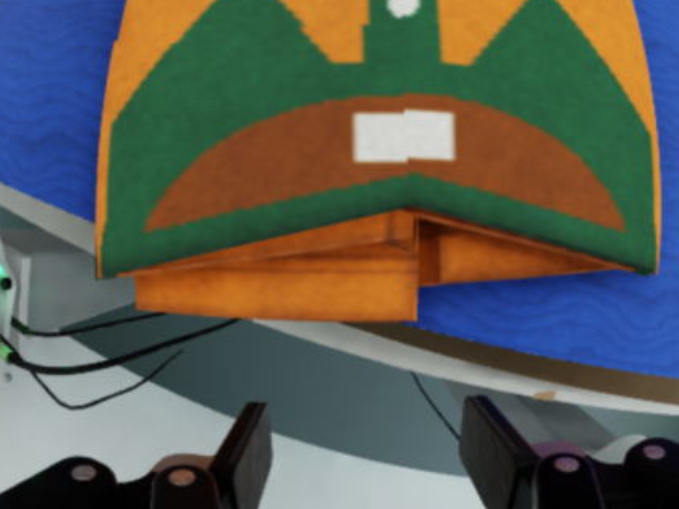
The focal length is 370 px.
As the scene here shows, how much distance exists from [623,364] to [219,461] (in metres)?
0.142

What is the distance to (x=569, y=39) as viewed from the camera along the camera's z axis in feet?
0.269

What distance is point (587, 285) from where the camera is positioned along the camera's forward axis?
0.110 m

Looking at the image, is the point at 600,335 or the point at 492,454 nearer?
the point at 492,454

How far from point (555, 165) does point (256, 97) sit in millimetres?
81

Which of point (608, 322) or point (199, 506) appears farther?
point (608, 322)

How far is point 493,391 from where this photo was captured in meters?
0.591

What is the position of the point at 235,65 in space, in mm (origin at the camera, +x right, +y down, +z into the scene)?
(-28, -49, 86)

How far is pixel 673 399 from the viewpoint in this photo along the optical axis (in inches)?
7.90

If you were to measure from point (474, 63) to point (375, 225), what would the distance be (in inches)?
1.99

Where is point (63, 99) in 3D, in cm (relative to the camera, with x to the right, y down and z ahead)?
(-11.0, -5.9, 11.0)

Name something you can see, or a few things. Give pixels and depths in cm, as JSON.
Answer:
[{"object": "shirt", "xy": [429, 100], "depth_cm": 8.5}]

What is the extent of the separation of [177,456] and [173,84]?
0.093 metres

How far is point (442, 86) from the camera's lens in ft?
0.278

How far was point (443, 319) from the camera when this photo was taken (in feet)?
0.368

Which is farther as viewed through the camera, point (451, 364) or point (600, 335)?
point (451, 364)

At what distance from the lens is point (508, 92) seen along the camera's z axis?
3.33 inches

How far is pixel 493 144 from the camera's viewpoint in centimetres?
8.6
